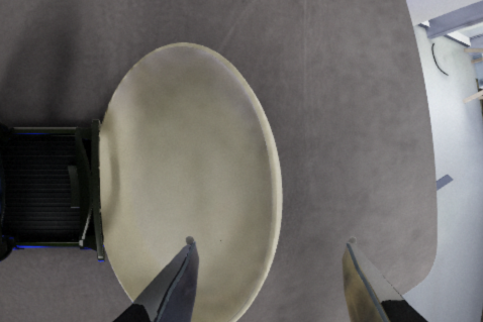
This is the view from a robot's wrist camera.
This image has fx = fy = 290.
You're trying to reach the black plate rack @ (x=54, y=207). Move left or right?
Left
How far across, left or right, is pixel (x=329, y=84) from the jaws in cm?
8.1 cm right
Sideways, where's pixel (x=105, y=302) compared to the fingertips in cm?
16.5 cm left
